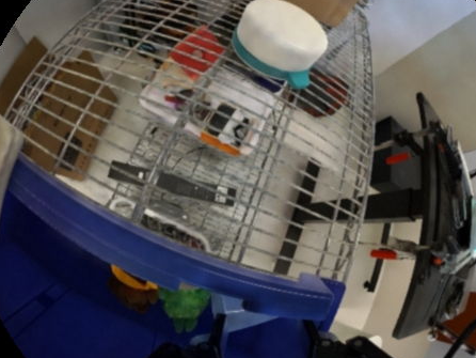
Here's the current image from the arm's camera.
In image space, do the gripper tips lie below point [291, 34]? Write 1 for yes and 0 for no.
1
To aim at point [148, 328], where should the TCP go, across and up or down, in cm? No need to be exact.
Left by 11 cm; down by 4 cm
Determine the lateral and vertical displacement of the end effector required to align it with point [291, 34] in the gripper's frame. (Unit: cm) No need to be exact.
Right by 4 cm; up by 28 cm
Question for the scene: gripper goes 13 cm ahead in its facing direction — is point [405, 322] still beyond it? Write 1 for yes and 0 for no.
0
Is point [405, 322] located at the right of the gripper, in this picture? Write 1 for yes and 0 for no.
1
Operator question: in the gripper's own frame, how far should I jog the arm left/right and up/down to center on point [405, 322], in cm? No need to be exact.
Right by 27 cm; down by 14 cm
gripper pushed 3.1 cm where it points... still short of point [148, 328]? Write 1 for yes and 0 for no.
0
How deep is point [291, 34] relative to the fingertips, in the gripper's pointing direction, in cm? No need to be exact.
3 cm
